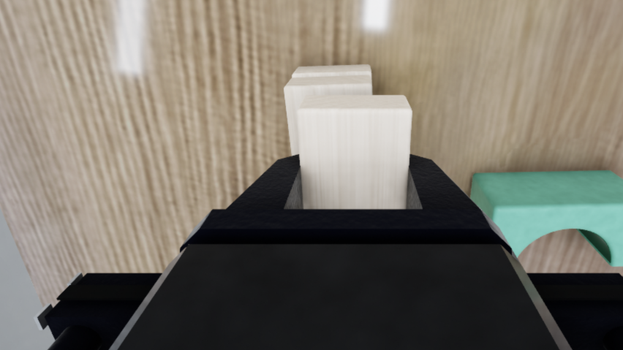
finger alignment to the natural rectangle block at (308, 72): left by 2 cm, up by 3 cm
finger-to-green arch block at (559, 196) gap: 8 cm
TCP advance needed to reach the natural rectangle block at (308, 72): 3 cm
